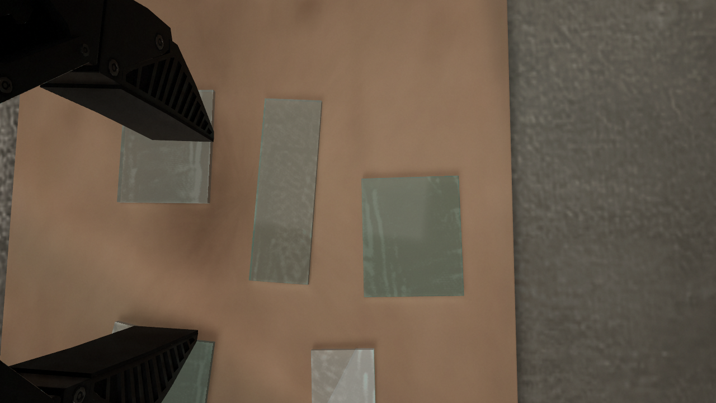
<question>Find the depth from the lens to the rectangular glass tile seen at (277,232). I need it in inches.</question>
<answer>8.3 in.</answer>
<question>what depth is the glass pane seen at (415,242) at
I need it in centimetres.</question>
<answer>20.6 cm.</answer>
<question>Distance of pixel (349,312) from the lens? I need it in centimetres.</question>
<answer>20.7 cm.</answer>
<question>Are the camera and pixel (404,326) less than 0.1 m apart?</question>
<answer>No.</answer>
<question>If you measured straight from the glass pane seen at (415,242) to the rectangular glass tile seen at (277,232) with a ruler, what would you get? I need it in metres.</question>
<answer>0.063 m.</answer>
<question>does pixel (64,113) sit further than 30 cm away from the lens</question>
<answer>No.</answer>
